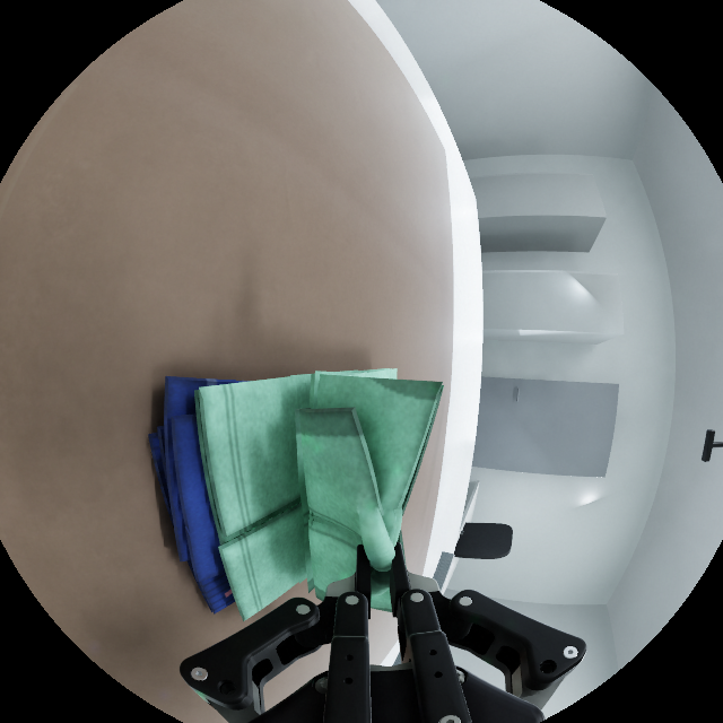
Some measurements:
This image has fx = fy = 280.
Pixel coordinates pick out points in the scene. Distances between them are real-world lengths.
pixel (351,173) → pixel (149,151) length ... 9 in.
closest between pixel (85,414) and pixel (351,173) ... Pixel (85,414).
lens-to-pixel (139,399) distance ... 4 in.
